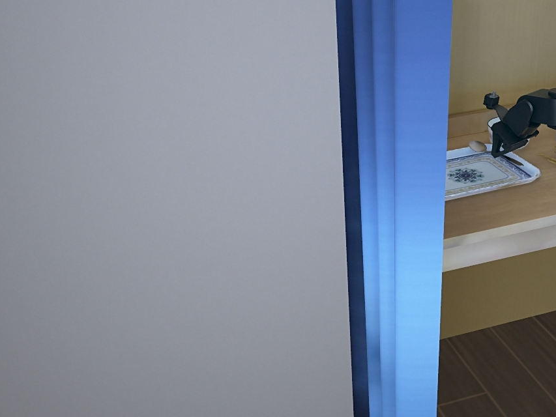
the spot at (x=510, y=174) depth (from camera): 1.6 metres
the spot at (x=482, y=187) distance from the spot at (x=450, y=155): 0.2 metres
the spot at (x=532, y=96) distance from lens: 1.4 metres
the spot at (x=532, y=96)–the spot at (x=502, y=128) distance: 0.1 metres
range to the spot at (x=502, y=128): 1.4 metres
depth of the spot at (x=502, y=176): 1.5 metres
